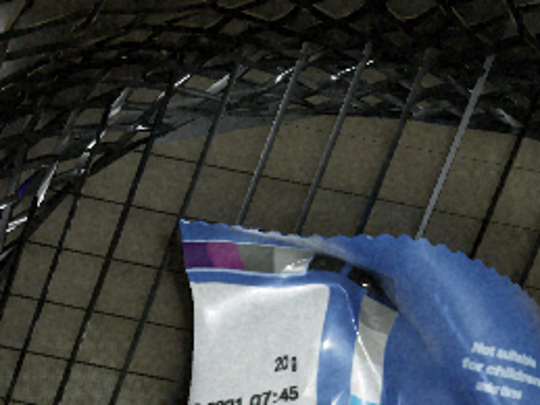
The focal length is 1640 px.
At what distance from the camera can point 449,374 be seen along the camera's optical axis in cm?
23.3

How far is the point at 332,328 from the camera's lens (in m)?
0.239

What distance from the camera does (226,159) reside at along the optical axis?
0.244 metres

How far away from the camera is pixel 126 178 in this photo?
24.4cm

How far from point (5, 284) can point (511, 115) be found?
0.079 meters

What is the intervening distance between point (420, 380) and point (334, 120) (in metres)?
0.040

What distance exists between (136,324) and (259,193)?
0.027 m

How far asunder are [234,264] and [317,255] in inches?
0.48

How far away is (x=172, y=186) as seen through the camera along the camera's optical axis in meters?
0.245

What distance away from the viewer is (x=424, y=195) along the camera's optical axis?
24.6 cm

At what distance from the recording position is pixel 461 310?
22.9 cm

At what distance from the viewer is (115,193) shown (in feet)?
0.802

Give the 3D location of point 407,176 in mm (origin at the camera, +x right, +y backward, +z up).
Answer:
(20, -245, 4)

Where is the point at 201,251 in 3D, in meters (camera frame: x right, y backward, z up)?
(-0.010, -0.238, -0.007)
